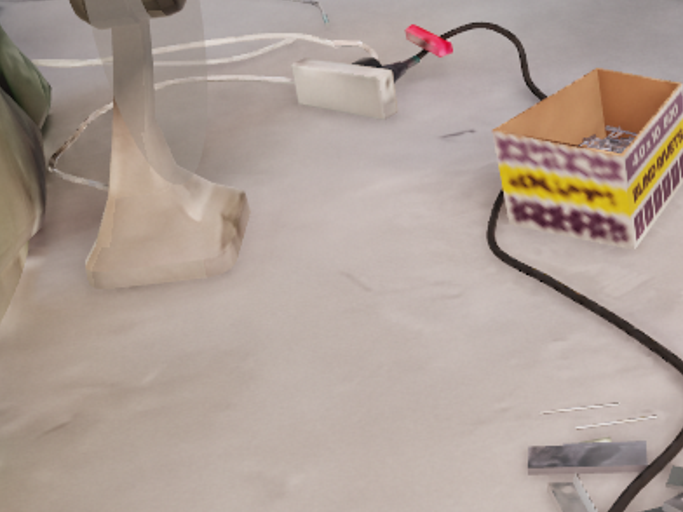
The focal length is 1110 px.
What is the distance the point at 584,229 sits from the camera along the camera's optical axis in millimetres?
832

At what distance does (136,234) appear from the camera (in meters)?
0.891

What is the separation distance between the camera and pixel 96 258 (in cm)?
89.4

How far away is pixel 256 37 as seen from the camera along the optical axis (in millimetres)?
1255

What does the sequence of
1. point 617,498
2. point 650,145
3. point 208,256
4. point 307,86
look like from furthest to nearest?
point 307,86 > point 208,256 > point 650,145 > point 617,498

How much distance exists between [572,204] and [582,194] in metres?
0.015

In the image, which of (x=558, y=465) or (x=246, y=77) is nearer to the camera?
(x=558, y=465)

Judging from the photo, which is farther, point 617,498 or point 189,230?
point 189,230

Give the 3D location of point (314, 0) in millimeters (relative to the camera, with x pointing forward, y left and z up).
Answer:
(1511, 37, 346)

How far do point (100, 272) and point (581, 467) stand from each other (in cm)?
43.7

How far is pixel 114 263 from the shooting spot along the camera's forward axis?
0.889 metres

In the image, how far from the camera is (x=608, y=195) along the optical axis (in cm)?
80.1

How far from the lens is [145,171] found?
887 mm

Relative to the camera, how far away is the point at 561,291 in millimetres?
774

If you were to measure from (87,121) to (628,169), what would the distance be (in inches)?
24.63

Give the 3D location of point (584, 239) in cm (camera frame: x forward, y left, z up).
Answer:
(83.8, -17.9, 1.2)

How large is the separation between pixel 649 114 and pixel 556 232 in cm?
12.9
